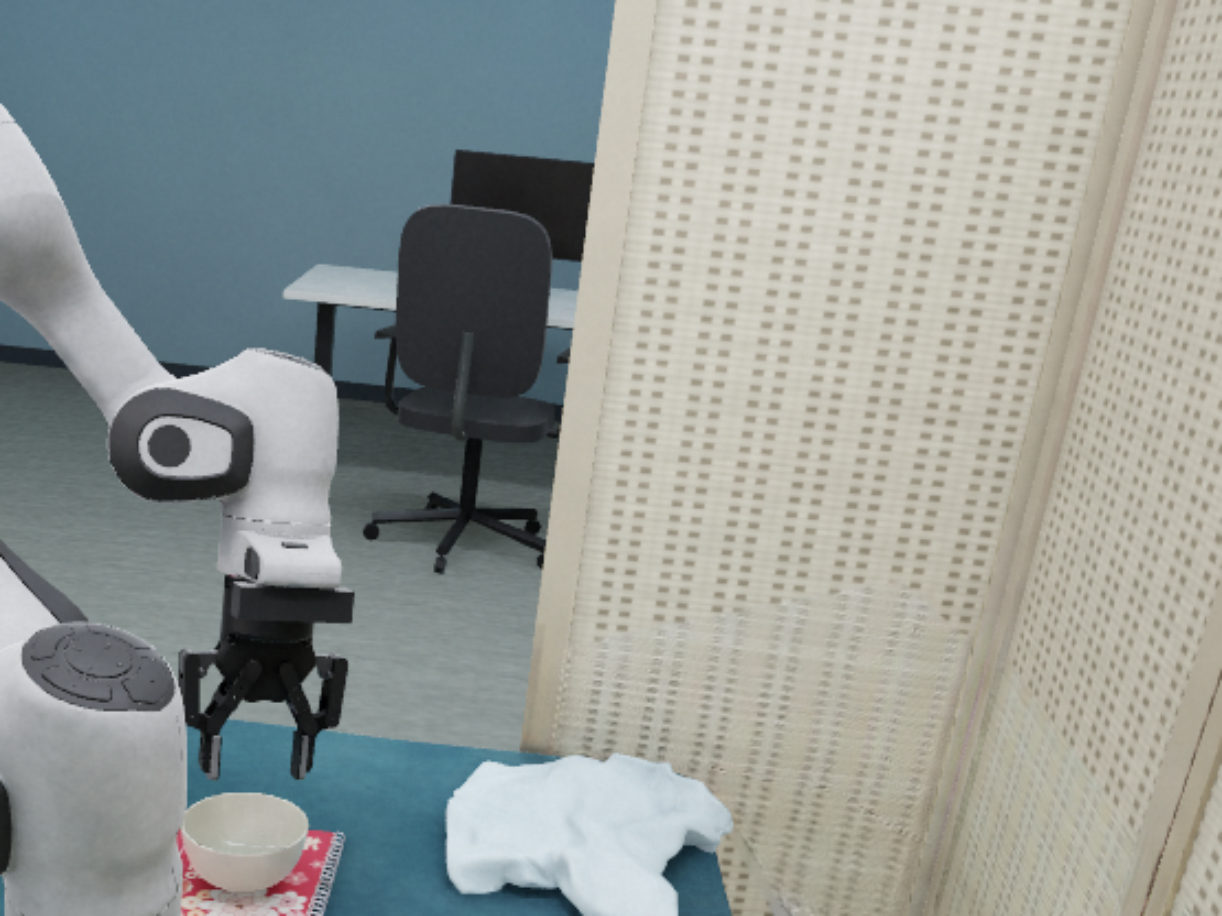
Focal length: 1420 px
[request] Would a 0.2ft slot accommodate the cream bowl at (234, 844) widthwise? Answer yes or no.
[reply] no
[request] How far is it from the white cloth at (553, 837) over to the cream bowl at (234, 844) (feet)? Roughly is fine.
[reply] 1
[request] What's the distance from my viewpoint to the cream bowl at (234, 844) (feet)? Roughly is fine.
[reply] 4
